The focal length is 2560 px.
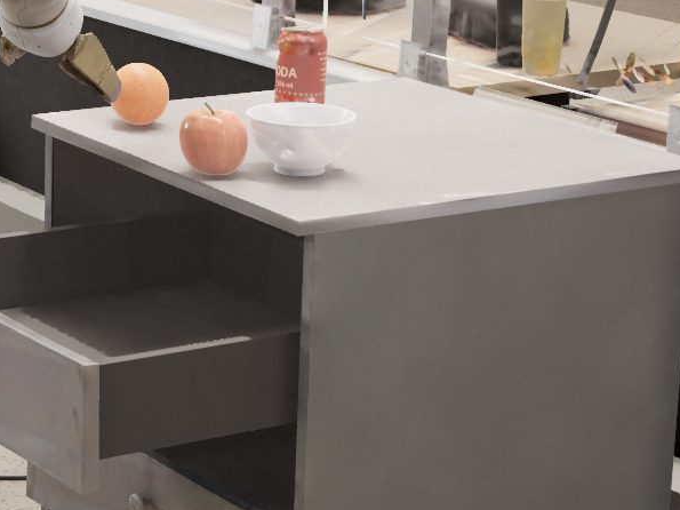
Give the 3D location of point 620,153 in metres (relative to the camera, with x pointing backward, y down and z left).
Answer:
(-3.192, -0.126, -0.349)

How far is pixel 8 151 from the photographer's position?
485.9cm

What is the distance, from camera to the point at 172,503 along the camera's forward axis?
310.3cm

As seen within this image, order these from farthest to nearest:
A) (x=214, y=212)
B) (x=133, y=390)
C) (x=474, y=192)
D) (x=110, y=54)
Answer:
(x=110, y=54) → (x=214, y=212) → (x=474, y=192) → (x=133, y=390)

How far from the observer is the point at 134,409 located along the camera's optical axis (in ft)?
9.129

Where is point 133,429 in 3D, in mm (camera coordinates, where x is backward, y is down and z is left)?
(-2788, 190, 225)

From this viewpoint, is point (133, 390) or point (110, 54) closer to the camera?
point (133, 390)

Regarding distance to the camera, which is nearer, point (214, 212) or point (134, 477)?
point (134, 477)

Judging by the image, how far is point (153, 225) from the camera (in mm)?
3361

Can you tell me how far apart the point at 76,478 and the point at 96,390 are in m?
0.102

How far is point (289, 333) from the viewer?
113.49 inches

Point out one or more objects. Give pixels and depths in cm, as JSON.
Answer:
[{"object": "red soda can", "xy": [295, 64], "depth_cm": 324.8}, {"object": "white bowl", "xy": [276, 126], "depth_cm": 296.2}, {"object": "red apple", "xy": [208, 129], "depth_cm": 296.2}, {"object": "orange", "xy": [151, 88], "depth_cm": 320.1}]

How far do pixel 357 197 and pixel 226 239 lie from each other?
49.4 centimetres

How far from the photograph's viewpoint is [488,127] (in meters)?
3.310

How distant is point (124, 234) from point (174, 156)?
0.283 meters

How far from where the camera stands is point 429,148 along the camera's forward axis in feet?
10.434

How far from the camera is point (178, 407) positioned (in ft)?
9.241

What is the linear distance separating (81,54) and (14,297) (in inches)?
16.94
